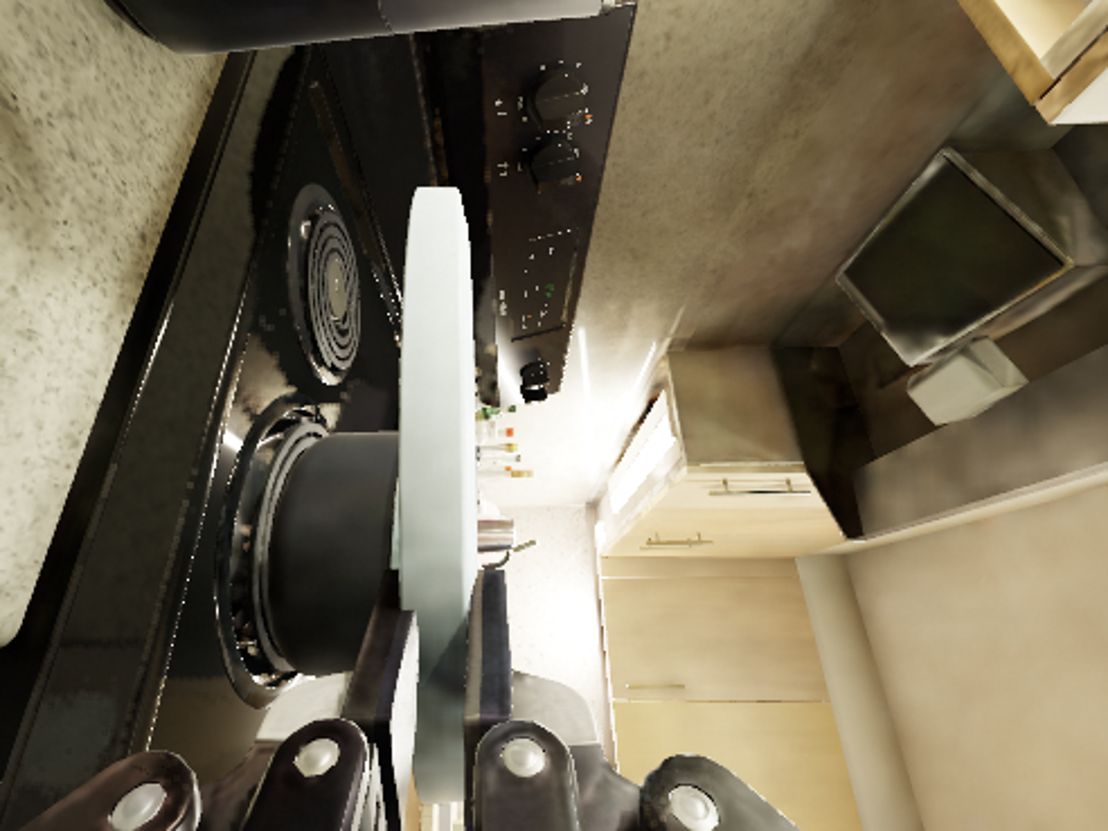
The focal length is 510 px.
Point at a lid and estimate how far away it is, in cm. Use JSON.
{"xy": [442, 663], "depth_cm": 9.4}
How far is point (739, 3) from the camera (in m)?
0.541
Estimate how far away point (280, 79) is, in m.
0.409
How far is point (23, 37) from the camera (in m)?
0.240
